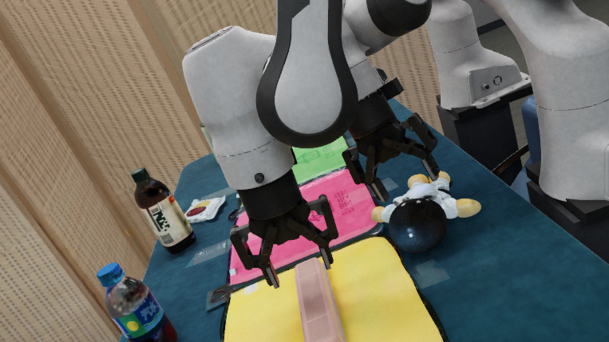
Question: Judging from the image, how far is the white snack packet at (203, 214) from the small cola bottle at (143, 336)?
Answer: 43.7 cm

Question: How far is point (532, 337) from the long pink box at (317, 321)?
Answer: 26.0 cm

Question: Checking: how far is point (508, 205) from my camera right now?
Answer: 71.2 cm

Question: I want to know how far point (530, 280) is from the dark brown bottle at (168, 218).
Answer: 69.3 cm

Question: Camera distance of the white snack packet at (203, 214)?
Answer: 110.3 cm

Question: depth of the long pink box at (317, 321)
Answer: 60.8 cm

